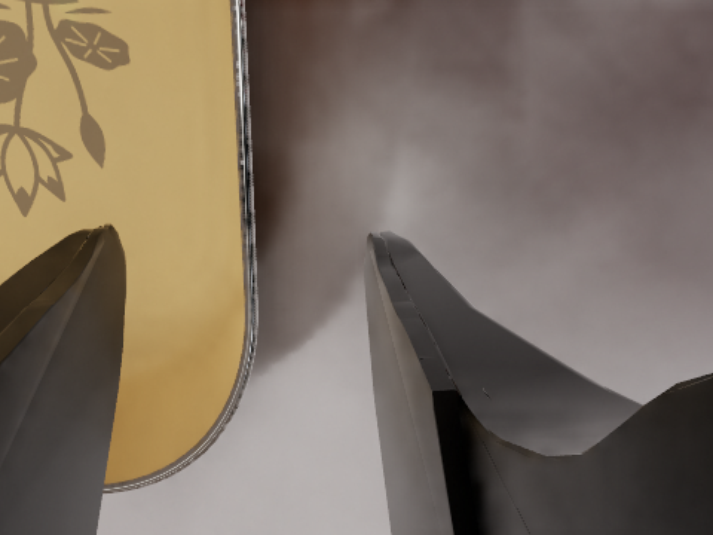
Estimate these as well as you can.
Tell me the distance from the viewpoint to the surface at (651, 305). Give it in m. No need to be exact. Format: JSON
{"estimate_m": 0.17}

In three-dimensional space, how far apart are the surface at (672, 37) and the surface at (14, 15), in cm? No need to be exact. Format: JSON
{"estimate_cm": 12}

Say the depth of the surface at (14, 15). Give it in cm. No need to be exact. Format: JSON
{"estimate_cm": 19}

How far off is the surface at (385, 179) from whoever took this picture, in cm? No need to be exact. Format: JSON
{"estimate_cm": 18}

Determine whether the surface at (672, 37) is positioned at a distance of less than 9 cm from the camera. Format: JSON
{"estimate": false}

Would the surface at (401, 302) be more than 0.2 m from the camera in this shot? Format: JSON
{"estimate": false}

